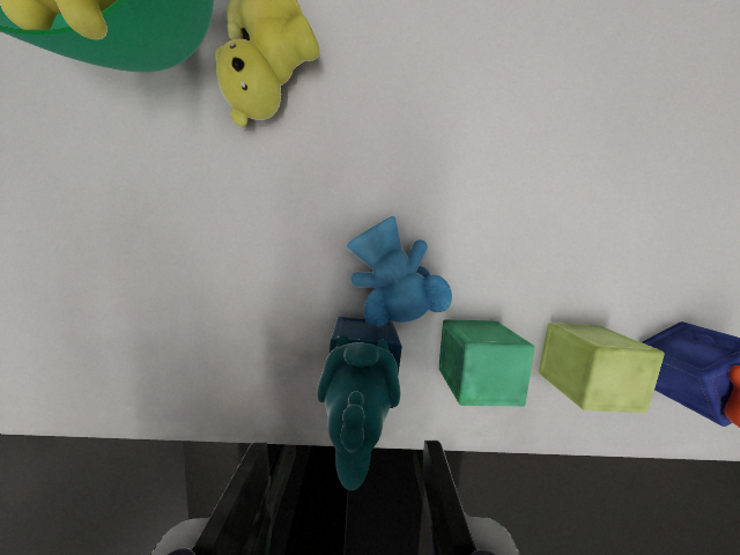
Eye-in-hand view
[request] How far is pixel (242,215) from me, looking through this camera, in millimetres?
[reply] about 220 mm
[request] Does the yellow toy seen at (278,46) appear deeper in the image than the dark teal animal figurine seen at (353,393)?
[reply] yep
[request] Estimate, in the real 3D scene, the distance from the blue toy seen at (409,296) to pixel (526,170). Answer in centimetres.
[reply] about 15.4 cm
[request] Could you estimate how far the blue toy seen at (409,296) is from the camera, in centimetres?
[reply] about 19.5 cm
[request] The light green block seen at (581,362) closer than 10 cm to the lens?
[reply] nope
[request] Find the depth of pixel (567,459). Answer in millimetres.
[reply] about 1005 mm
